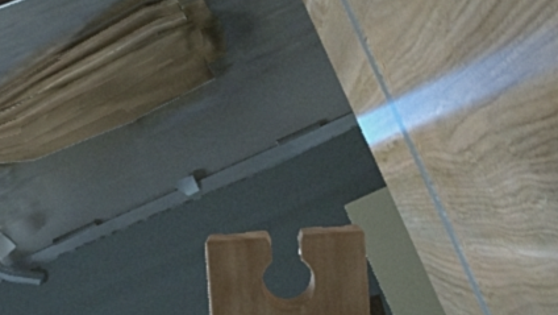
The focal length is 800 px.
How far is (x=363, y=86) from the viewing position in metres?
0.79

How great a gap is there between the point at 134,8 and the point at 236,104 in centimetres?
36.1

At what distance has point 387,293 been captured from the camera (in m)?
2.01

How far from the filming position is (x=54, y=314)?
202.7cm

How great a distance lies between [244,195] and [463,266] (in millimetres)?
1381

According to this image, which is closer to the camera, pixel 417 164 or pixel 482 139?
pixel 482 139

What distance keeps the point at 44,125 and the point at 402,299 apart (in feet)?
3.26

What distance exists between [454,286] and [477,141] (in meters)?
0.31

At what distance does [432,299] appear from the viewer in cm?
201.3

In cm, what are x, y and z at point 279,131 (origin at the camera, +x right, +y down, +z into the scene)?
(0.2, -7.0, 212.4)

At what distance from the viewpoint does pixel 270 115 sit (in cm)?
212.7

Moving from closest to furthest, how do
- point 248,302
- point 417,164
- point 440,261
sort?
point 248,302
point 417,164
point 440,261

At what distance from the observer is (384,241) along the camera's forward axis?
2025 mm

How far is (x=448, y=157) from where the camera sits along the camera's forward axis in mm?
588

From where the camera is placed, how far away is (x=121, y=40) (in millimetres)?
2018

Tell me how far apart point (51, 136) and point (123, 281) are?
1.339 ft

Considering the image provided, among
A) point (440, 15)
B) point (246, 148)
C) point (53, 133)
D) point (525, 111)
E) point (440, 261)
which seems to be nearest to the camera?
point (525, 111)

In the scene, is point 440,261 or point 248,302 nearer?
point 248,302

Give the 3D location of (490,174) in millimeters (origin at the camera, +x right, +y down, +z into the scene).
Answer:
(132, 11, 504)

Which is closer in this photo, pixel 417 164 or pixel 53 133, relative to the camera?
pixel 417 164

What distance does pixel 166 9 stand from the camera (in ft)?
6.69

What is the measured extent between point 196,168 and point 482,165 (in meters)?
1.64

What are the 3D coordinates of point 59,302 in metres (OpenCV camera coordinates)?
(-0.558, 0.369, 2.031)
